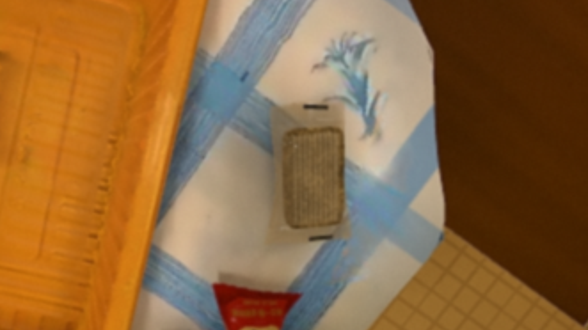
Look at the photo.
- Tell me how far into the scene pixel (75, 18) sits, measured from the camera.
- 241 mm
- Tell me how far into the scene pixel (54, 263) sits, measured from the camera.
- 251 mm
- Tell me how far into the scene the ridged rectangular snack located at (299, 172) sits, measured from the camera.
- 266 mm
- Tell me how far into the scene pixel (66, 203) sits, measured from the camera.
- 250 mm
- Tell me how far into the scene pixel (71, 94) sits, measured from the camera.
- 244 mm
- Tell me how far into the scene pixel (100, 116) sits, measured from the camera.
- 250 mm
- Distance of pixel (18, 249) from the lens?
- 245 mm
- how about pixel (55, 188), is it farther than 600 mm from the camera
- no
